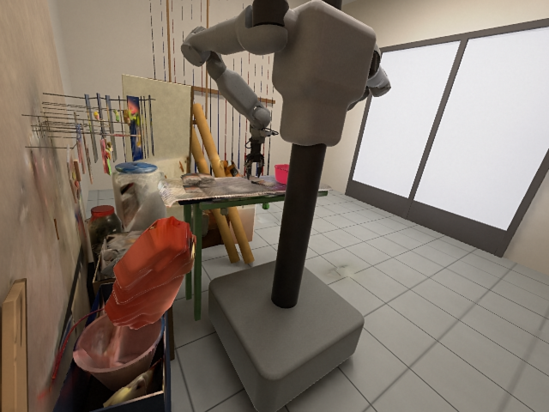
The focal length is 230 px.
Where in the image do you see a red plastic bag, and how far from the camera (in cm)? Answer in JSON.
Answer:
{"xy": [144, 275], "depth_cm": 51.5}

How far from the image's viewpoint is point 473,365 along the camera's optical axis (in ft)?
3.96

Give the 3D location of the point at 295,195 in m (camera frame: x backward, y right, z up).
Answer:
(-0.891, 0.080, 0.041)

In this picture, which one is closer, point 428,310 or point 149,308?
point 149,308

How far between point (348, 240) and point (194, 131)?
1.74 metres

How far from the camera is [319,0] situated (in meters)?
0.62

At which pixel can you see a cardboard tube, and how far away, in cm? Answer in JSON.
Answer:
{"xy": [205, 129], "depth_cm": 173.8}

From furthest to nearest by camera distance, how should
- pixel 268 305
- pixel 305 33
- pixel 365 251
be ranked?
pixel 365 251
pixel 268 305
pixel 305 33

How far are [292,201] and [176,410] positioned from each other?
90.1 cm

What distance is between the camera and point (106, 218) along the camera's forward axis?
1.08m

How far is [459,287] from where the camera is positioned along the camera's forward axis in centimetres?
184.1

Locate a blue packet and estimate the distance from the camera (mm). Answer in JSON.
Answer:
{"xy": [130, 105], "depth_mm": 816}

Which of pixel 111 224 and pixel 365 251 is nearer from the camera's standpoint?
pixel 111 224

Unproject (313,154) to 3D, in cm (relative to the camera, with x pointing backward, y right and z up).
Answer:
(-83.1, 13.8, 18.1)

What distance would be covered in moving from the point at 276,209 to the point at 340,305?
1906 millimetres

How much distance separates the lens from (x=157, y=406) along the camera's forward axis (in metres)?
0.50

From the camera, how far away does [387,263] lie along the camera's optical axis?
2.05 m

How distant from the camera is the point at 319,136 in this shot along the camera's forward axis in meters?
0.79

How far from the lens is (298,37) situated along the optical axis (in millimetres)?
656

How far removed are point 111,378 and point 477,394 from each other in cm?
148.0
